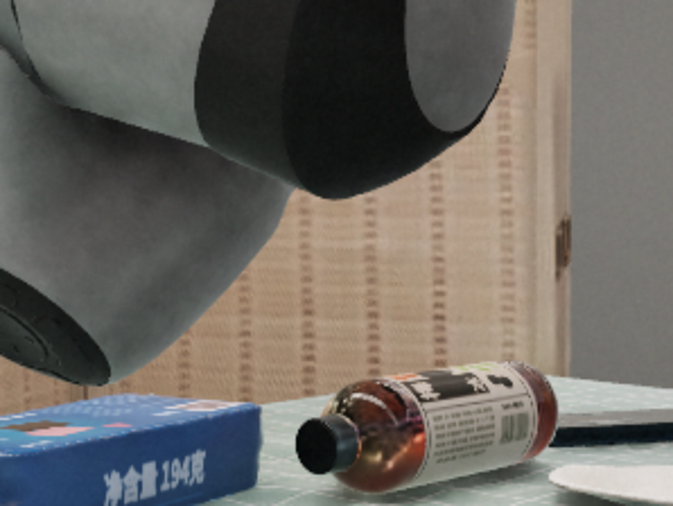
Can you tell how far the brown drink bottle located at (418, 450) is from the camera, in inches? No need to be exact. Just the number.
37
Can you tell how far the surface at (256, 111) is from the camera, in inches? No need to be exact. Just the number.
17
Can you tell how far the surface at (525, 236) is from the camera, in inches? No need to be exact. Just the number.
61
